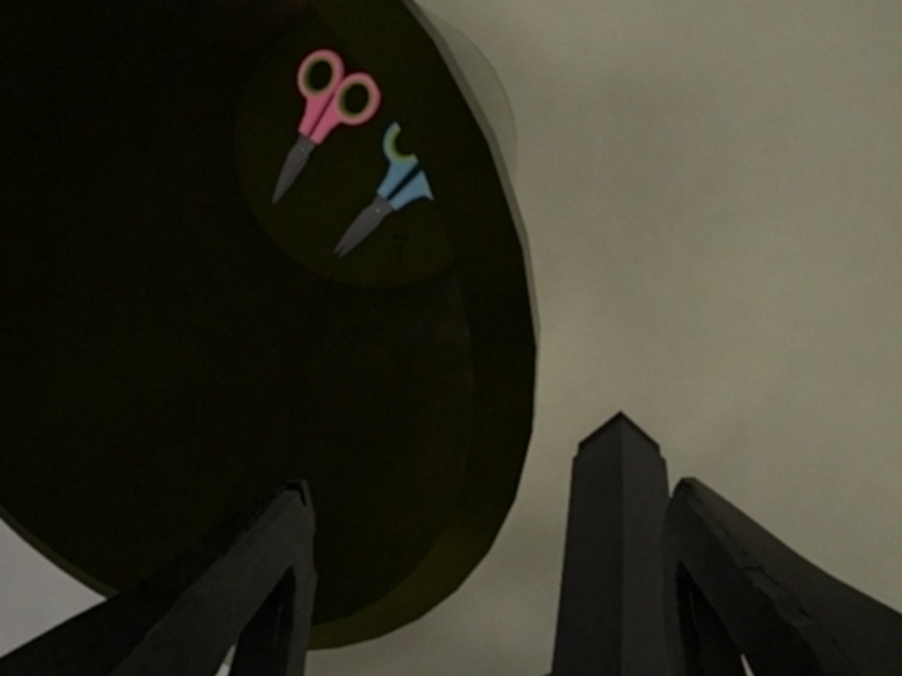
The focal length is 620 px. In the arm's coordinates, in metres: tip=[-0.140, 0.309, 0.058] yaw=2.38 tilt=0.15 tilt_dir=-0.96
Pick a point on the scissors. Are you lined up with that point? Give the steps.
Scissors: at (411, 188)
Going straight down, the gripper lands at: (522, 358)
Error right in the image ≈ -0.107 m
Error up in the image ≈ -0.033 m, after correcting for the viewing angle (in raw pixels, the point is above the landing spot)
Image right, in the arm's axes = (cos(yaw), sin(yaw)) = (cos(2.38), sin(2.38)) = (-0.724, 0.690)
Image up, in the arm's axes = (-sin(yaw), cos(yaw)) = (-0.690, -0.724)
Move = error right × image right + error up × image up = -0.107 × (-0.724, 0.690) + (-0.033) × (-0.690, -0.724) = (0.100, -0.050) m
New position = tip + move = (-0.140, 0.309) + (0.100, -0.050) = (-0.040, 0.259) m
Distance to move = √(0.100² + (-0.050)²) = 0.112 m
Lined up (within 0.02 m)? 0.112 ≥ 0.02, so no
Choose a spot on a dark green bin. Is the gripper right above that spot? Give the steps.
Dark green bin: at (90, 135)
Going straight down, the gripper lands at: (522, 358)
Error right in the image ≈ -0.254 m
Error up in the image ≈ 0.044 m
Image right, in the arm's axes = (cos(yaw), sin(yaw)) = (cos(2.38), sin(2.38)) = (-0.724, 0.690)
Image up, in the arm's axes = (-sin(yaw), cos(yaw)) = (-0.690, -0.724)
Move = error right × image right + error up × image up = -0.254 × (-0.724, 0.690) + 0.044 × (-0.690, -0.724) = (0.154, -0.207) m
New position = tip + move = (-0.140, 0.309) + (0.154, -0.207) = (0.014, 0.102) m
Distance to move = √(0.154² + (-0.207)²) = 0.258 m
Lined up (within 0.02 m)? 0.258 ≥ 0.02, so no
